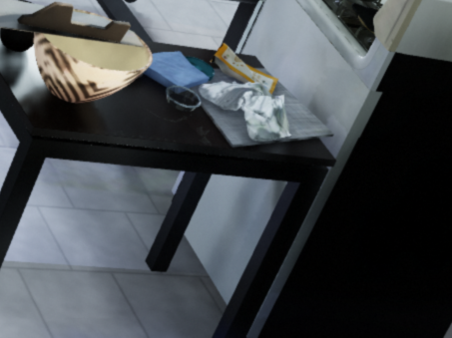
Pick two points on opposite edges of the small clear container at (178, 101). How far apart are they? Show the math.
Real size ≈ 9.3 cm
Edges: (165, 92), (200, 104)
Apparent size = √((200 - 165)² + (104 - 92)²) = 37 px
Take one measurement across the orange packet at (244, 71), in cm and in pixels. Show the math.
Real size ≈ 18.6 cm
Edges: (216, 52), (273, 90)
Apparent size = √((273 - 216)² + (90 - 52)²) = 69 px
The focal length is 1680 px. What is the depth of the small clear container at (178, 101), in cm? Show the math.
Distance = focal length · real size / apparent size = 1680 · 9.3 / 37 = 422.3 cm
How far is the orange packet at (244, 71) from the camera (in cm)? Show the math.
Distance = focal length · real size / apparent size = 1680 · 18.6 / 69 = 452.9 cm
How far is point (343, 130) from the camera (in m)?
4.55
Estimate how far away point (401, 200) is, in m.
4.76
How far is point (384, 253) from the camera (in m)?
4.86
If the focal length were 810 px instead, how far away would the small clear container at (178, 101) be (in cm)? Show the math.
Distance = focal length · real size / apparent size = 810 · 9.3 / 37 = 203.6 cm
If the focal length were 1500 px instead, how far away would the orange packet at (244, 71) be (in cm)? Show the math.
Distance = focal length · real size / apparent size = 1500 · 18.6 / 69 = 404.3 cm
